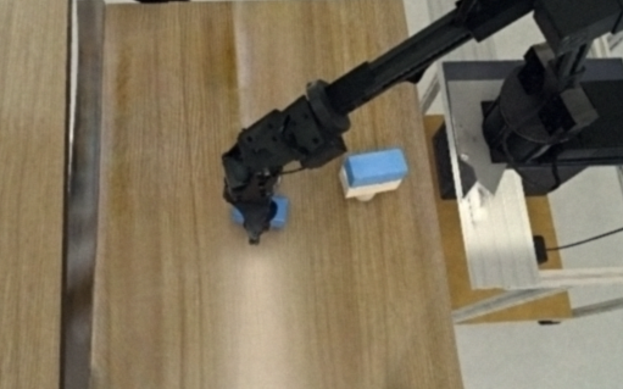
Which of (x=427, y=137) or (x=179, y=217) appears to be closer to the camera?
(x=179, y=217)

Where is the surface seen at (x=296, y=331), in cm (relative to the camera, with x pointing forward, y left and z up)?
(60.3, 1.7, -15.3)

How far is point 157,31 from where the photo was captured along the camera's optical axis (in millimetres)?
713

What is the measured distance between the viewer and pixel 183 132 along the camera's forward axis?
66.9cm

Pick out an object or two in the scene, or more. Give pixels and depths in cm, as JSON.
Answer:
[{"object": "blue rectangular block", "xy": [388, 168], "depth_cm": 57.8}, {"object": "natural wood rectangular block", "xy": [352, 193], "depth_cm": 61.4}]

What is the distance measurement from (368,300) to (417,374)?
9.6 cm

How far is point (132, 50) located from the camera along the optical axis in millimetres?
700

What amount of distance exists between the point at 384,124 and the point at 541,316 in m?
0.73

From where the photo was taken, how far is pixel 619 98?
2.233 feet

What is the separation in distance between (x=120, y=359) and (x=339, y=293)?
25.3 centimetres

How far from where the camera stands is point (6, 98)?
0.52 m

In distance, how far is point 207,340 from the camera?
590 millimetres

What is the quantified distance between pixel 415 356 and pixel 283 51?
0.41m

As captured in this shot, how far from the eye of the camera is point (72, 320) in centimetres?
57.9

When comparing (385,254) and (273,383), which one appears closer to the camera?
(273,383)

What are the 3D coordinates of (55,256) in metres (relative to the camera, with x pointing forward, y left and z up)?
(0.476, 0.230, -0.056)

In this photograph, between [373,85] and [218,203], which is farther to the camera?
[218,203]

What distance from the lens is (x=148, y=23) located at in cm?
71.5
